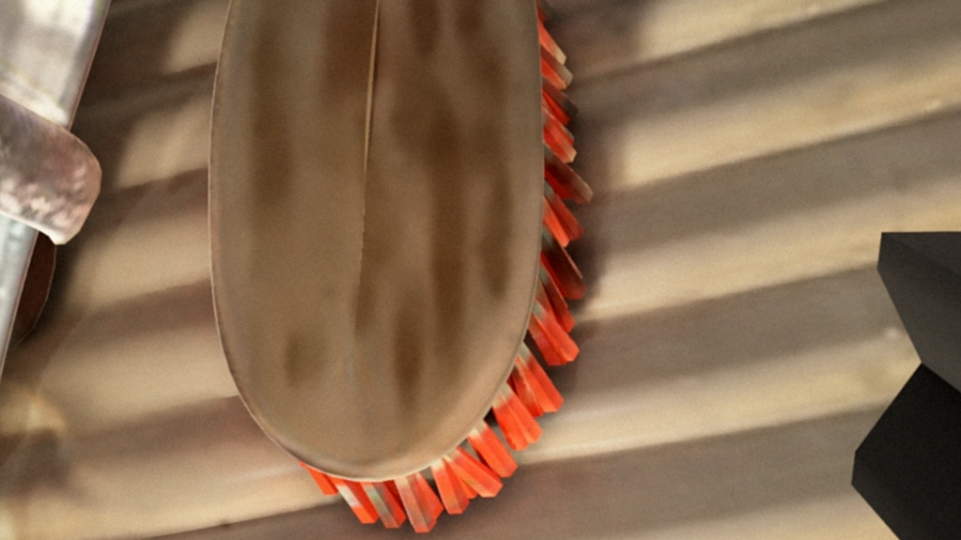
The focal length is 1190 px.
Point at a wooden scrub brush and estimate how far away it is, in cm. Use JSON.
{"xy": [328, 165], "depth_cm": 21.3}
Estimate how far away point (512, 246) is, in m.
0.205
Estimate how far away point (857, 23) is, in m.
0.243
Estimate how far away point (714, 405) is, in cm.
22.8
